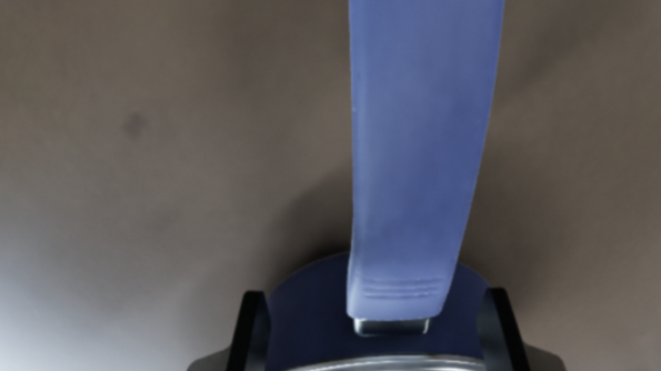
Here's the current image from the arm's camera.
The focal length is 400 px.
### With 34 mm more along my pointing direction, would I still be short of the surface at <48, 152>?
Yes.

### The surface at <56, 226> right of the gripper?
No.

### What depth does the camera see the surface at <56, 226> at? Reply in plain English.
The distance between the lens and the surface at <56, 226> is 217 mm.

